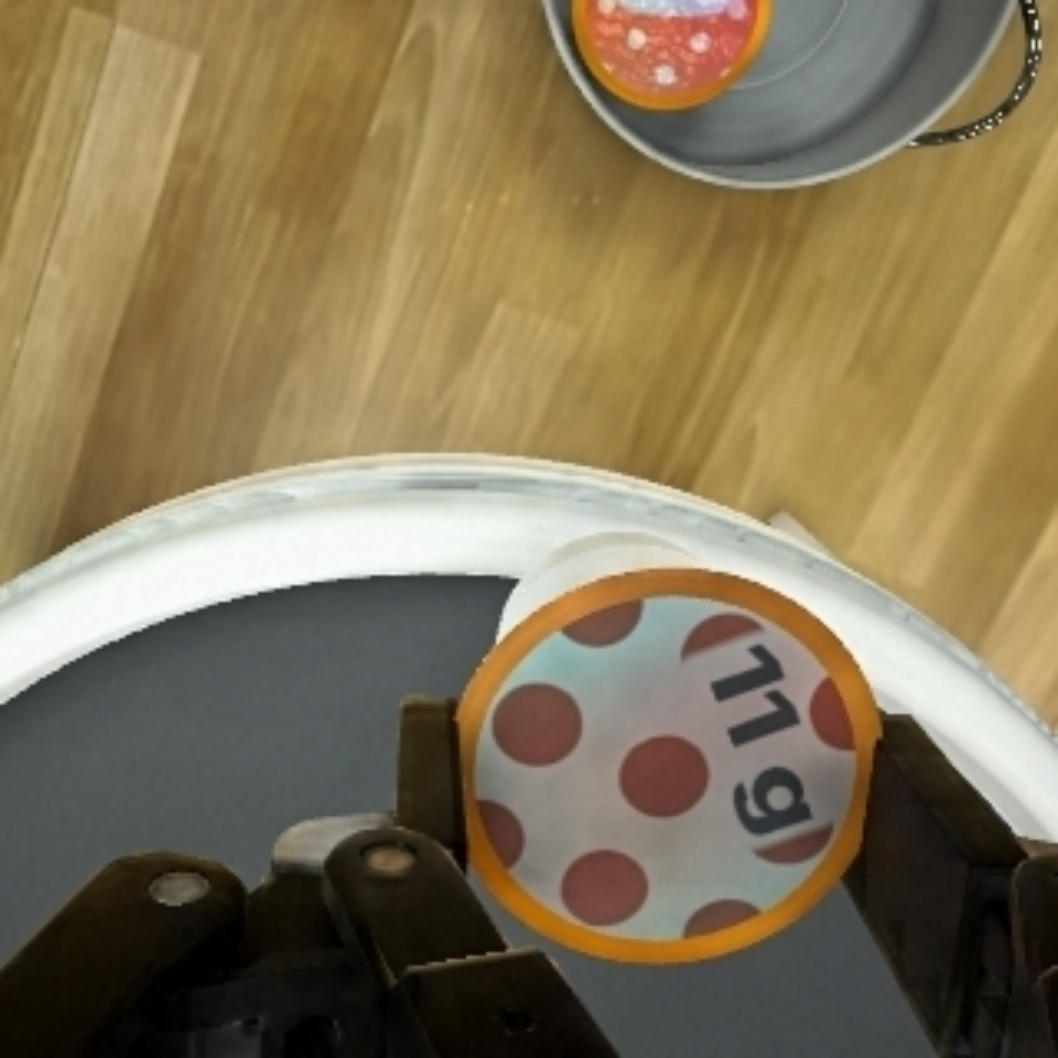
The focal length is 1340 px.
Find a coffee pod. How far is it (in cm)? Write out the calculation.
Pixel: (610, 818)
Opposite edges: (473, 677), (857, 852)
Apparent span = √((857 − 473)² + (852 − 677)²) = 422 px
Actual span ≈ 5.1 cm
Distance = focal length × actual span / apparent span = 1340 × 5.1 / 422 = 16.2 cm
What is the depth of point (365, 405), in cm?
42.3
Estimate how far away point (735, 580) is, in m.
0.150
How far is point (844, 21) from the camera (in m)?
0.385
